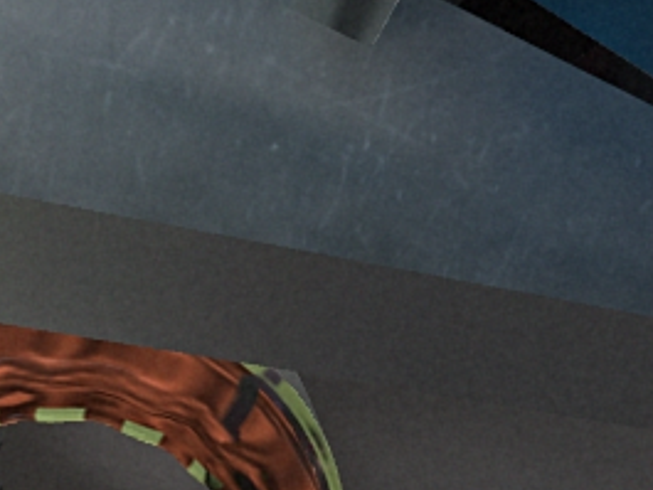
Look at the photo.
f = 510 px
Estimate depth: pixel (407, 1). Measure in centimeters. Answer in a sentence.
That's 16.1 cm.
What's the camera's distance to pixel (210, 365) (centimeters)? Tell me briefly.
Roughly 8.9 cm.
Looking at this photo, what's the depth of pixel (434, 173) (centimeters)? Tell me briefly.
16.2 cm or so.
How far off is pixel (434, 173) from pixel (210, 365) (centimeters)? Tell me briefly.
9.8 cm or so.
Please report the distance between the lens and pixel (267, 392). Measure in centimeters. Answer in a sentence.
It's roughly 9.7 cm from the lens.
the depth at pixel (314, 380) (centimeters)? Tell me briefly.
Around 14.3 cm.
Give me the depth of pixel (141, 289). Measure in centimeters. Answer in a sentence.
I'd estimate 5.3 cm.
How far back from the lens is pixel (646, 291) (centimeters)? Tell me briefly.
Somewhere near 17.1 cm.
